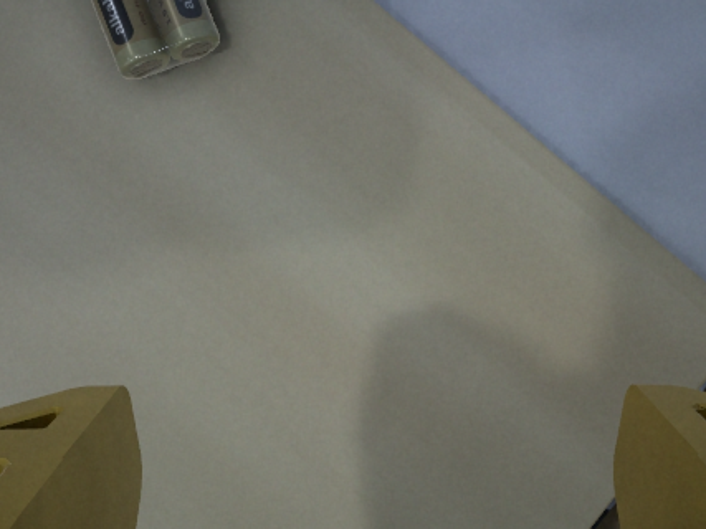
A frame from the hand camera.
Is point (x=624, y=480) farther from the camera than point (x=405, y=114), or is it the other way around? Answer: Point (x=405, y=114).
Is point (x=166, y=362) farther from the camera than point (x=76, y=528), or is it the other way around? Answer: Point (x=166, y=362).
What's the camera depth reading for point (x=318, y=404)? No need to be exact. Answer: 0.24 m.
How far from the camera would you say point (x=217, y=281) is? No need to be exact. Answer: 0.24 m.
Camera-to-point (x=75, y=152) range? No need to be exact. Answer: 0.25 m.
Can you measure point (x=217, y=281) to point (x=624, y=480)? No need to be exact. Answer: 0.16 m.
